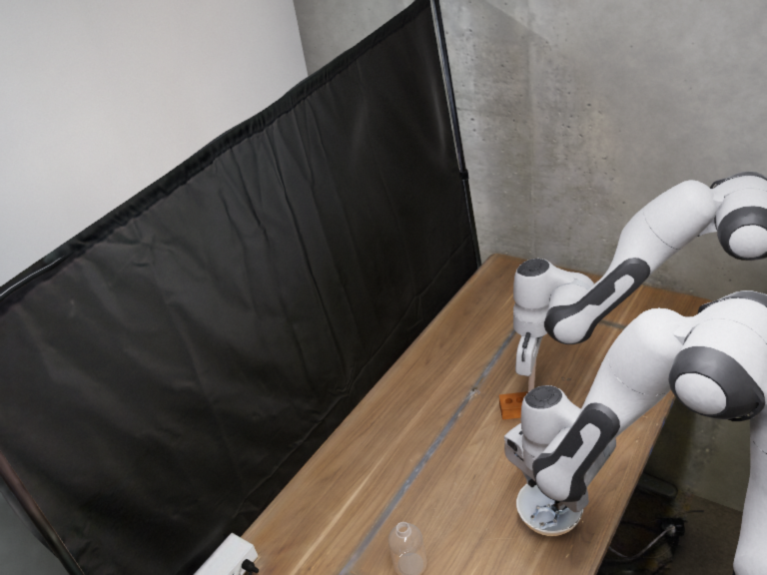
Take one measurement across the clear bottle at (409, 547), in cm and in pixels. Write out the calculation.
True size: about 7.1 cm
Opposite edges: (390, 552), (424, 545)
Size in the image = sqrt((424 - 390)^2 + (552 - 545)^2) = 35 px
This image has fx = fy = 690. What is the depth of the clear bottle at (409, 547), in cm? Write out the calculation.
Depth = focal length * true size / size in the image = 690 * 7.1 / 35 = 140.0 cm
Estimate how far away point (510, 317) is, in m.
2.124
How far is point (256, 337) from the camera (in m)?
1.529
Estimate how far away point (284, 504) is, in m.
1.674
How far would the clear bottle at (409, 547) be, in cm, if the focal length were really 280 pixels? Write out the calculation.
Depth = focal length * true size / size in the image = 280 * 7.1 / 35 = 56.8 cm
